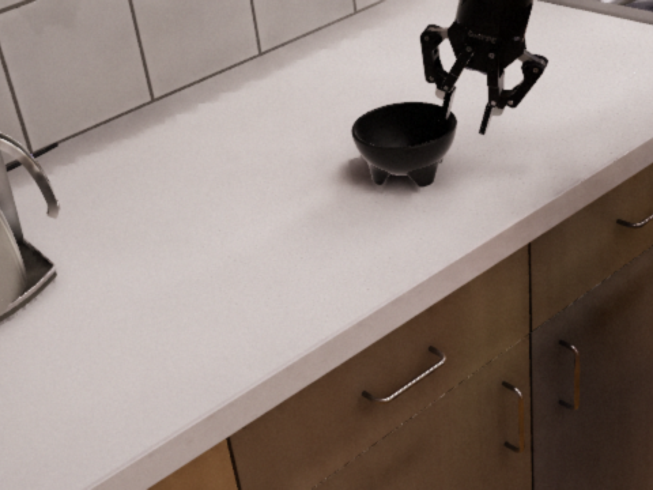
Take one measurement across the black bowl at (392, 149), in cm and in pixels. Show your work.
True size ≈ 11.1 cm
Opposite edges: (353, 140), (451, 146)
Size in the image = √((451 - 353)² + (146 - 140)²) = 98 px
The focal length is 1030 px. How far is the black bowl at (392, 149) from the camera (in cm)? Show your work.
Distance from the camera = focal length × true size / size in the image = 1030 × 11.1 / 98 = 116.7 cm
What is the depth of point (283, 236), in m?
1.14
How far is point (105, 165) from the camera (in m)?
1.36
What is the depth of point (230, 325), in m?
1.01
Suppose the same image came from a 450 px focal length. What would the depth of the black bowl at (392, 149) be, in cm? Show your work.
Distance from the camera = focal length × true size / size in the image = 450 × 11.1 / 98 = 51.0 cm
